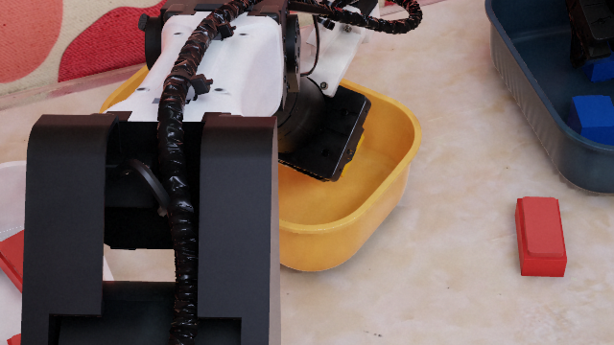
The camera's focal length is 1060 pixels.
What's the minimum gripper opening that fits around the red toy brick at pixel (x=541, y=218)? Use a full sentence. The red toy brick at pixel (x=541, y=218) is approximately 36 mm in width.
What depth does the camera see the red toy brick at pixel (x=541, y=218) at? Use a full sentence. The red toy brick at pixel (x=541, y=218) sits 811 mm from the camera.
